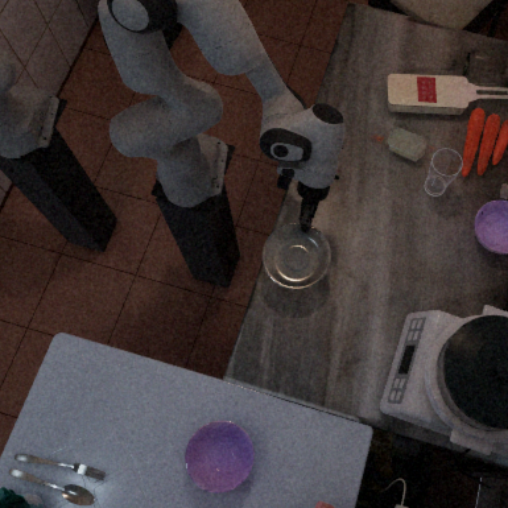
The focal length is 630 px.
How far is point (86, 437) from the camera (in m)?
1.45
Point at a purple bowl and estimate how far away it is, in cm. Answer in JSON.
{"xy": [215, 449], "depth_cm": 145.8}
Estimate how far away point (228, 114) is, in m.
2.65
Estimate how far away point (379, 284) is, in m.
1.62
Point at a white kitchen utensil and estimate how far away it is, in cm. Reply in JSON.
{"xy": [449, 93], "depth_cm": 177.3}
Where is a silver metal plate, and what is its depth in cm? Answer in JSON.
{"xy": [288, 257], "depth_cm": 155.8}
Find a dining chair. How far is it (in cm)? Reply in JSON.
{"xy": [471, 8], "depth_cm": 232.7}
